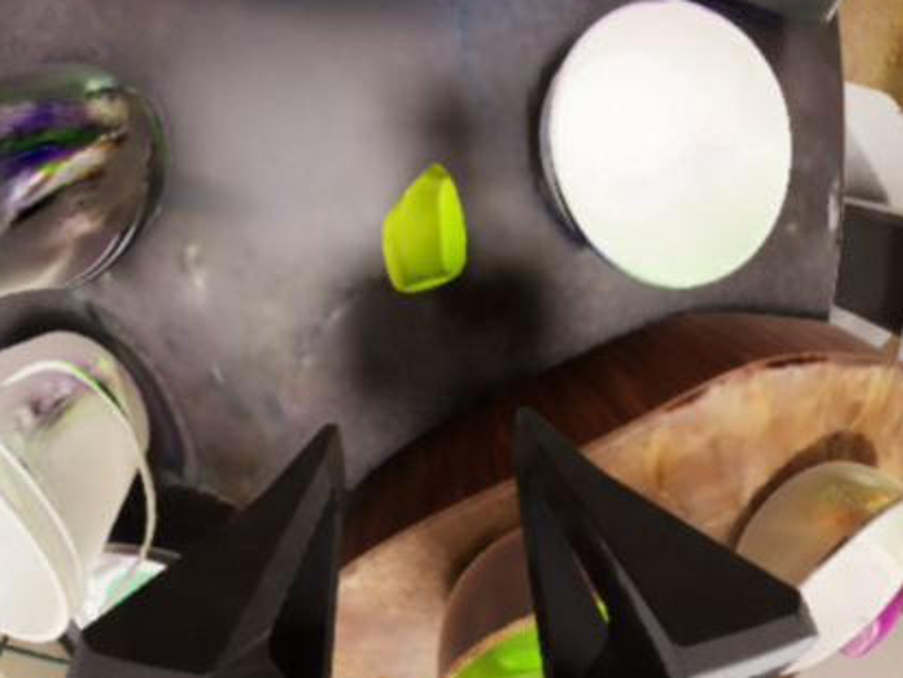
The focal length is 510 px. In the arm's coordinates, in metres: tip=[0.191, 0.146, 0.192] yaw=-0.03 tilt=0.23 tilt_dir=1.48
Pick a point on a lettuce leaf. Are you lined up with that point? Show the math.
Lettuce leaf: pixel (434, 241)
Spot straight below the gripper: (417, 290)
Gap right in the picture ≈ 0.008 m
Gap up in the picture ≈ 0.023 m
Picture right, in the arm's axes = (cos(yaw), sin(yaw)) = (cos(-0.03), sin(-0.03)) = (1.000, -0.030)
Picture up, in the arm's axes = (-sin(yaw), cos(yaw)) = (0.030, 1.000)
Move = gap right · picture right + gap up · picture up = 0.008 · (1.000, -0.030) + 0.023 · (0.030, 1.000) = (0.009, 0.023) m
Target = tip + move = (0.191, 0.146) + (0.009, 0.023) = (0.200, 0.169) m
Length of the move = √(0.009² + 0.023²) = 0.025 m
Lined up (within 0.02 m)? 0.025 ≥ 0.02, so no
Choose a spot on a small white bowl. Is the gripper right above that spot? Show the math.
Small white bowl: pixel (648, 103)
Spot straight below the gripper: (417, 290)
Gap right in the picture ≈ 0.112 m
Gap up in the picture ≈ 0.088 m
Picture right, in the arm's axes = (cos(yaw), sin(yaw)) = (cos(-0.03), sin(-0.03)) = (1.000, -0.030)
Picture up, in the arm's axes = (-sin(yaw), cos(yaw)) = (0.030, 1.000)
Move = gap right · picture right + gap up · picture up = 0.112 · (1.000, -0.030) + 0.088 · (0.030, 1.000) = (0.115, 0.085) m
Target = tip + move = (0.191, 0.146) + (0.115, 0.085) = (0.306, 0.231) m
Length of the move = √(0.115² + 0.085²) = 0.143 m
Lined up (within 0.02 m)? 0.143 ≥ 0.02, so no
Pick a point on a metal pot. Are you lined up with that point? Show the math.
Metal pot: pixel (88, 173)
Spot straight below the gripper: (417, 290)
Gap right in the picture ≈ -0.114 m
Gap up in the picture ≈ 0.069 m
Picture right, in the arm's axes = (cos(yaw), sin(yaw)) = (cos(-0.03), sin(-0.03)) = (1.000, -0.030)
Picture up, in the arm's axes = (-sin(yaw), cos(yaw)) = (0.030, 1.000)
Move = gap right · picture right + gap up · picture up = -0.114 · (1.000, -0.030) + 0.069 · (0.030, 1.000) = (-0.112, 0.072) m
Target = tip + move = (0.191, 0.146) + (-0.112, 0.072) = (0.079, 0.218) m
Length of the move = √((-0.112)² + 0.072²) = 0.133 m
Lined up (within 0.02 m)? 0.133 ≥ 0.02, so no
